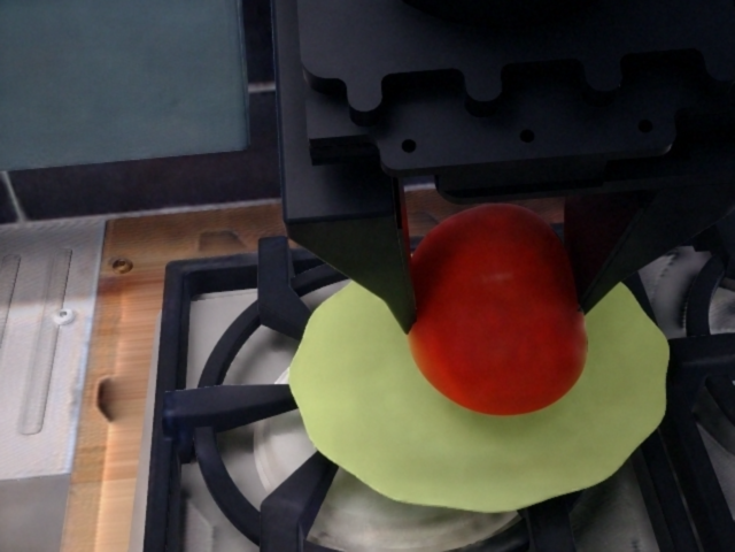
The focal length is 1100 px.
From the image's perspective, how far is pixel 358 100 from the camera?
18.2 cm

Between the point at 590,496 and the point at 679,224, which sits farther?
the point at 590,496

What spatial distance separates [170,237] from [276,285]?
8.1 cm

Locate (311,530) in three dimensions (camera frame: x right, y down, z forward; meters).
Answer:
(-0.014, 0.066, 0.284)

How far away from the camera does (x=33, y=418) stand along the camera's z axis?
333mm

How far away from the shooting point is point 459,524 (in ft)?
0.916

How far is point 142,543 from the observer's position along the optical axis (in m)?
0.285

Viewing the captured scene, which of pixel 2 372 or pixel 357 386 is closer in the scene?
pixel 357 386

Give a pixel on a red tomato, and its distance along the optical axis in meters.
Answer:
(479, 268), 0.255 meters

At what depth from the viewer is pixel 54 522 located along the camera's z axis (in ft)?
1.094

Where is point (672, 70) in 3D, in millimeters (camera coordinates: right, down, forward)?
(52, -35, 188)

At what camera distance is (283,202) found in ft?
0.664

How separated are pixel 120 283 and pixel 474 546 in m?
0.170

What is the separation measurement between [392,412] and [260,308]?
6.1cm

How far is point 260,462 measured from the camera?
0.300m

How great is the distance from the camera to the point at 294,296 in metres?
0.322

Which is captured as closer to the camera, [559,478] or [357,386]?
[559,478]

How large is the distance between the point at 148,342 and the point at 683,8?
8.65 inches
